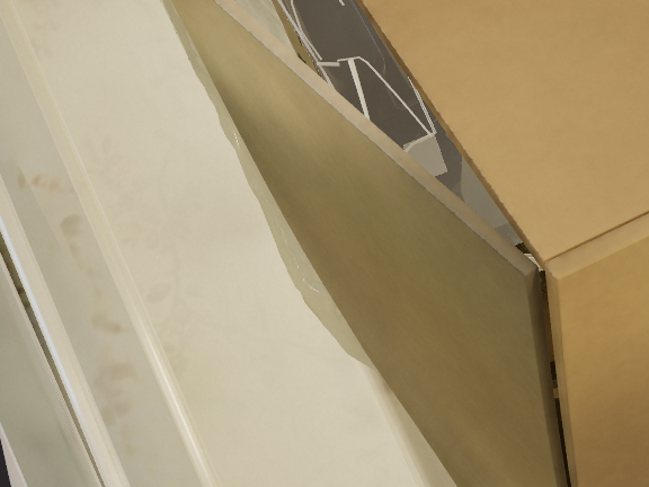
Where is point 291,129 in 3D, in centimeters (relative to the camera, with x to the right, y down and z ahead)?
(-0.6, -1.9, 15.7)

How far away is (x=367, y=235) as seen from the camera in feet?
0.522

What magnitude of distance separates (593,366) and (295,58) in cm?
6.1

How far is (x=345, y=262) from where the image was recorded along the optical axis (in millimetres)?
187

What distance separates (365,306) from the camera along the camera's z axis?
199 millimetres

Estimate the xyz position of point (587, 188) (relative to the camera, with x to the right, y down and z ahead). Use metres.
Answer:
(0.033, -0.007, 0.117)

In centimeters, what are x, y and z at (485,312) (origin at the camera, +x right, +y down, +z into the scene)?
(2.3, 1.0, 13.5)

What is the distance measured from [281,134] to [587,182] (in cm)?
6.3

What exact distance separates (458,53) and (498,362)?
47 millimetres

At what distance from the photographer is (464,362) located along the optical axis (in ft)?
0.524

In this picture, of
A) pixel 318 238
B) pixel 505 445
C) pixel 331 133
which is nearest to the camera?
pixel 331 133

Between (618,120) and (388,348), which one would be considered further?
(388,348)

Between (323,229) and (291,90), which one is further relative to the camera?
(323,229)

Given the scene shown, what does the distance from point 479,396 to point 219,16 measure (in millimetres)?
78

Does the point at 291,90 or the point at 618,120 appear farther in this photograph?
the point at 291,90

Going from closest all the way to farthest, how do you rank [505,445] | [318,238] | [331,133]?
[331,133], [505,445], [318,238]

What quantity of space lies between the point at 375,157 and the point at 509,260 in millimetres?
26

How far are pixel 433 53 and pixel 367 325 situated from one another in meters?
0.092

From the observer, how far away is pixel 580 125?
122mm

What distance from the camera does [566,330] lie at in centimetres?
12.0

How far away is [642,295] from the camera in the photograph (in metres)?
0.121

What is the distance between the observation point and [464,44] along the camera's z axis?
134 mm

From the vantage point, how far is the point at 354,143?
0.135 m
